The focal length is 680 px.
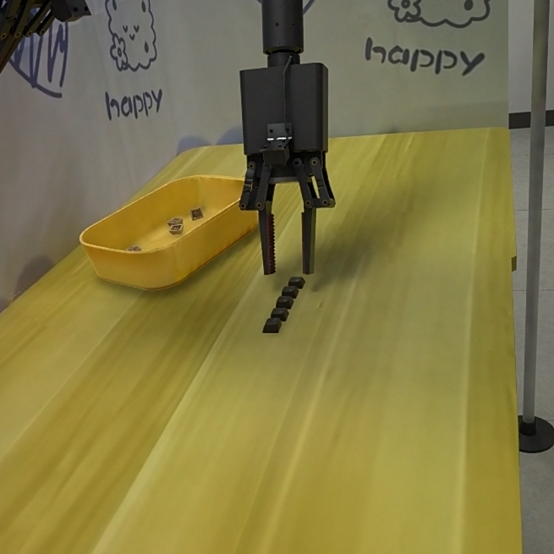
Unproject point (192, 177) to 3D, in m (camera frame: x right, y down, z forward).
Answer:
(-0.127, -0.149, 1.017)

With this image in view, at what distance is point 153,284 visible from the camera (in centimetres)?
82.8

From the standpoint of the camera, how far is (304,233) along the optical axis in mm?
768

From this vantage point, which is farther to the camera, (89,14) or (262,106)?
(262,106)

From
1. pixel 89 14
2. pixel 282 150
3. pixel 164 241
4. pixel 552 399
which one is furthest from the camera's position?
pixel 552 399

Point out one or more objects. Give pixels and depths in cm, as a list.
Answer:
- yellow plastic container (107, 240): 92.1 cm

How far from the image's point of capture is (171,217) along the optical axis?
3.319 ft

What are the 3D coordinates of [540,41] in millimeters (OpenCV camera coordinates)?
(438, -390, 1139)

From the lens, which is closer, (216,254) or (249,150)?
(249,150)

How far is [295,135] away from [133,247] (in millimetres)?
311

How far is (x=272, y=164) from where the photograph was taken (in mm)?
740

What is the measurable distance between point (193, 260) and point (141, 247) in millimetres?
140

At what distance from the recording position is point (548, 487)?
1411 millimetres

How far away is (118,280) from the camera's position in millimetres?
858

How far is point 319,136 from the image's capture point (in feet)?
2.45

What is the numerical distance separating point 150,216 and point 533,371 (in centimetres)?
91.9

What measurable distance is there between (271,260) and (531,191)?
691 mm

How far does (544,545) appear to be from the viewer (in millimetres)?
1290
